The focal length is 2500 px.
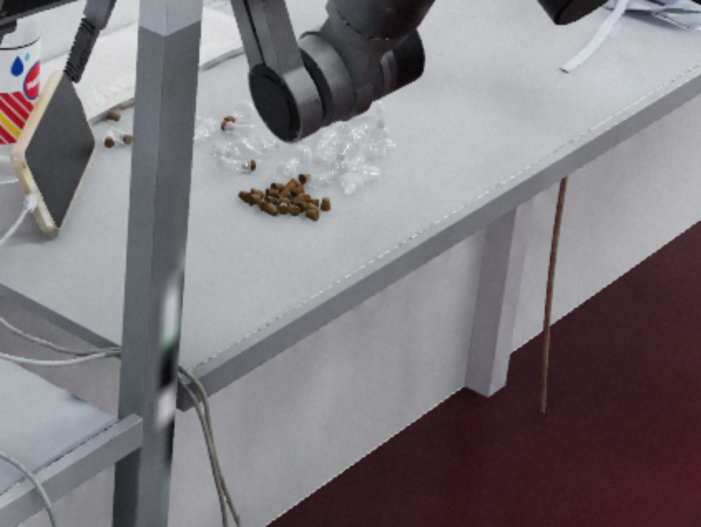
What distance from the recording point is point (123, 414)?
1810 millimetres

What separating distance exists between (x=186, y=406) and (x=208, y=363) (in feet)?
0.124

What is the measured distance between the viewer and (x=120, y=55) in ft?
7.313

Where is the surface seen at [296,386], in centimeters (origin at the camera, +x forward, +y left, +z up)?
(285.3, 6.2, -14.0)

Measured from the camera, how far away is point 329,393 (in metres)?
2.924

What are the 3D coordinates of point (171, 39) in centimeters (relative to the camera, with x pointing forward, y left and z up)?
(165.1, 11.7, 14.7)

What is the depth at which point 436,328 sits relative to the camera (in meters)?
3.085

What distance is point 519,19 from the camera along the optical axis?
2423 mm

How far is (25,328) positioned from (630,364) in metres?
1.142

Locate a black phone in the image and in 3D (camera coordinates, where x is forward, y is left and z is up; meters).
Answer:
[52, 120], at (2.035, 0.241, 0.115)

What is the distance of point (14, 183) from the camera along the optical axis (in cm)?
206.0

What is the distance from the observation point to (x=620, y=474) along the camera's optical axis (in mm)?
3077

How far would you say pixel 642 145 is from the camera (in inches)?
133.02
